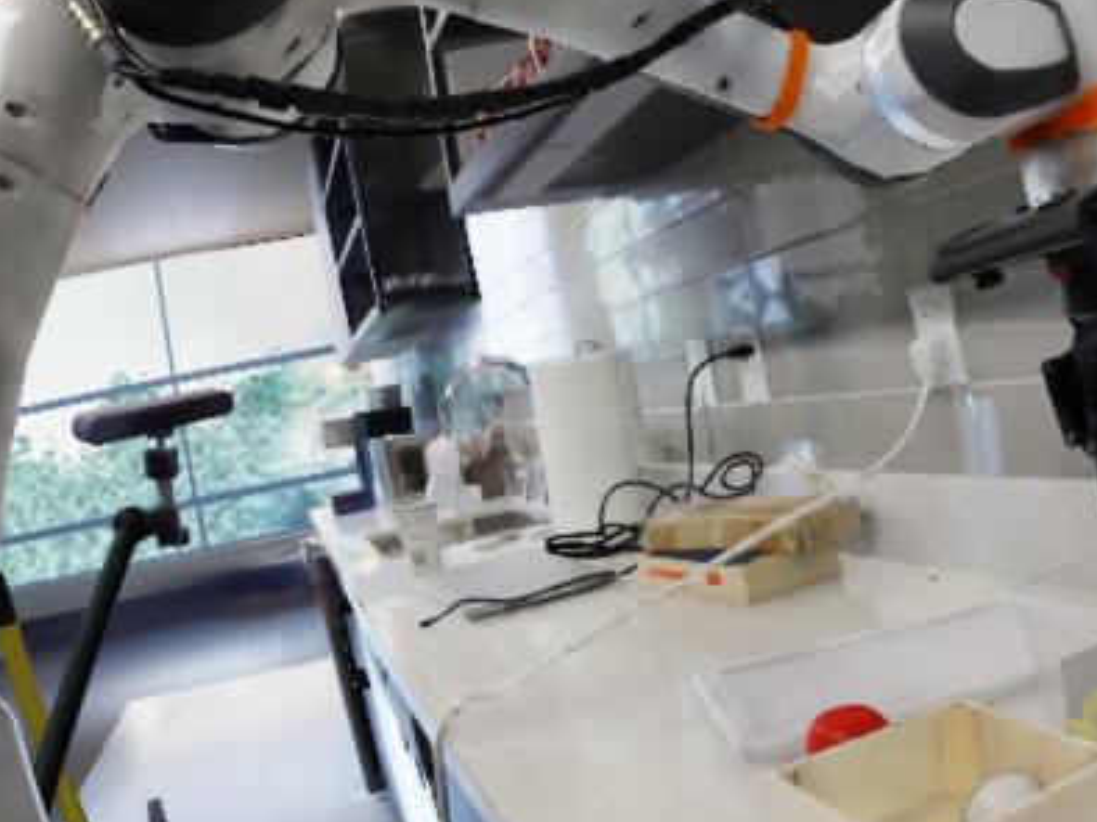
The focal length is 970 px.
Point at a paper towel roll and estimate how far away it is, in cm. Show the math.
Pixel: (588, 402)
Opposite edges: (540, 444), (630, 429)
Size in pixels = √((630 - 540)² + (444 - 429)²) = 91 px
Actual size ≈ 17.4 cm
Distance from the camera = focal length · actual size / size in pixels = 970 · 17.4 / 91 = 185.5 cm
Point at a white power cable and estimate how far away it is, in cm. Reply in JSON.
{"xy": [931, 355], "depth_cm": 100.2}
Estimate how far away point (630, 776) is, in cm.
66.8
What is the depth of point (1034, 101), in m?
0.46
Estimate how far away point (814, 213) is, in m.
1.20
